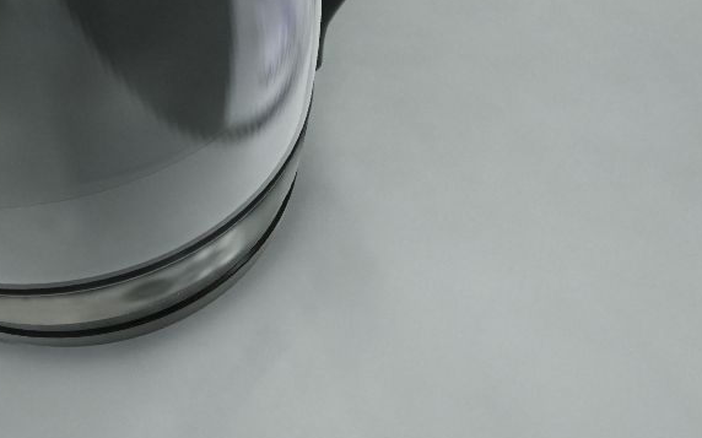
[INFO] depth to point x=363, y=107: 318 millimetres.
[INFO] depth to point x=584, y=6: 360 millimetres.
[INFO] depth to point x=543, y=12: 355 millimetres.
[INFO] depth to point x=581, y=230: 298 millimetres.
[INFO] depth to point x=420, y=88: 326 millimetres.
